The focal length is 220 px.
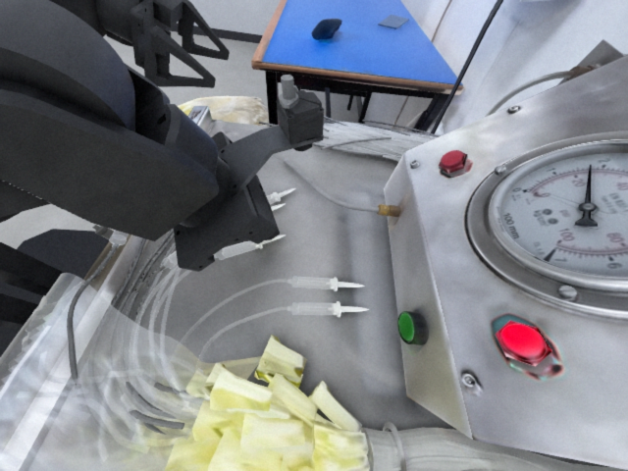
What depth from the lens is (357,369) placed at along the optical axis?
197mm

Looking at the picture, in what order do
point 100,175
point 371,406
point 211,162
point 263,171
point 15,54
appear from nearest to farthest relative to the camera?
1. point 15,54
2. point 100,175
3. point 211,162
4. point 371,406
5. point 263,171

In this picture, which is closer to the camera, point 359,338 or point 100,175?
point 100,175

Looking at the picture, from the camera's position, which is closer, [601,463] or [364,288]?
[601,463]

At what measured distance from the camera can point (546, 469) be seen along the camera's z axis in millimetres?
157

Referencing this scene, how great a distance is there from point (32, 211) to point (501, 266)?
74.47 inches

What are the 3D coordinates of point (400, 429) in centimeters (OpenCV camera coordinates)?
(7.1, 15.9, 17.7)

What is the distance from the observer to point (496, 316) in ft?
0.480

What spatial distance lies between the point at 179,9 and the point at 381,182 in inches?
15.71

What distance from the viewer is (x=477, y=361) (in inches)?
5.58

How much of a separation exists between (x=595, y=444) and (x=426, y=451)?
94mm

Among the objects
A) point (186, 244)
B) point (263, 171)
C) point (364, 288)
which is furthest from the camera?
point (263, 171)

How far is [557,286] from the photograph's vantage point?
13.2cm

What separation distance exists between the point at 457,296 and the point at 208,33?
1.671 ft

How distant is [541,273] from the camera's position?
0.454 feet

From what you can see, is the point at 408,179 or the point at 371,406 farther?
the point at 408,179

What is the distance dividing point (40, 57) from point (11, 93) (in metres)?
0.015

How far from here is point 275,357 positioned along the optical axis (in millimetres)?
178

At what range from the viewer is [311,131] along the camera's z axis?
147 millimetres

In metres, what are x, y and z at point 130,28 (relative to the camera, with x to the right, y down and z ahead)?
(-0.248, -0.278, 0.291)

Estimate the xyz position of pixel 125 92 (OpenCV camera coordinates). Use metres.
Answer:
(-0.088, -0.067, 0.101)

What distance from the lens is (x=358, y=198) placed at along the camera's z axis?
318 millimetres

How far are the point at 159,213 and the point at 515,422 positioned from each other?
23.1 centimetres
